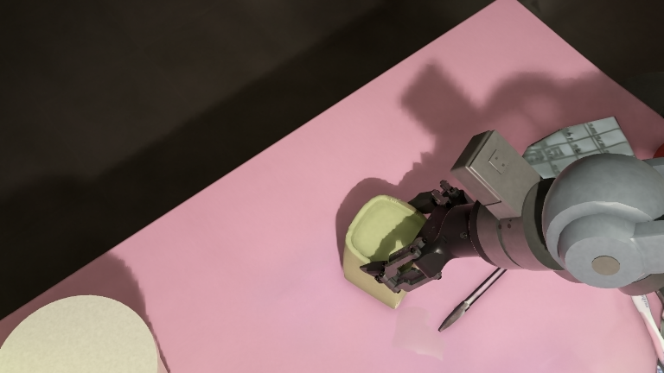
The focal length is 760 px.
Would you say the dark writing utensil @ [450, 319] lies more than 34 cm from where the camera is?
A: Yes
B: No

A

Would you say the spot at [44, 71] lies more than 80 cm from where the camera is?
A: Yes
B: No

A

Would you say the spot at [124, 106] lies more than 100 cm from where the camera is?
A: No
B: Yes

B

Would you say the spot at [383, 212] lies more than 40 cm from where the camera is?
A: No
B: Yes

B

